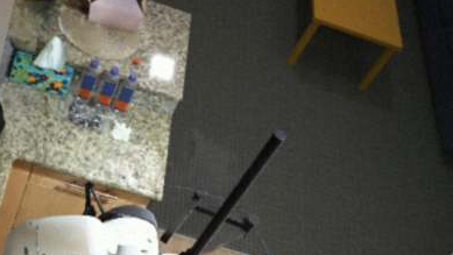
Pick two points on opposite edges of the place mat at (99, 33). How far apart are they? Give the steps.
True size ≈ 33.7 cm
Endpoints: (60, 12), (133, 53)
Size in the image = √((133 - 60)² + (53 - 12)²) = 84 px
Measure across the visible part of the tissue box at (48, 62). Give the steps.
True size ≈ 22.6 cm
Endpoints: (16, 53), (73, 70)
Size in the image = √((73 - 16)² + (70 - 53)²) = 59 px
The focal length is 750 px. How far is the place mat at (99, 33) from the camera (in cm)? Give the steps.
Depth = focal length · true size / size in the image = 750 · 33.7 / 84 = 300.9 cm
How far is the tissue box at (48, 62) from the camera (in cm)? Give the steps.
Depth = focal length · true size / size in the image = 750 · 22.6 / 59 = 287.3 cm
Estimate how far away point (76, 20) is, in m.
3.034
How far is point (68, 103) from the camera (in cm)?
294.5
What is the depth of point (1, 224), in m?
3.115
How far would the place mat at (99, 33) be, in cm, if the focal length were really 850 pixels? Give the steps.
Depth = focal length · true size / size in the image = 850 · 33.7 / 84 = 341.0 cm
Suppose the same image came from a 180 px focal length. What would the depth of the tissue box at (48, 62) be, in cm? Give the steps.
Depth = focal length · true size / size in the image = 180 · 22.6 / 59 = 68.9 cm
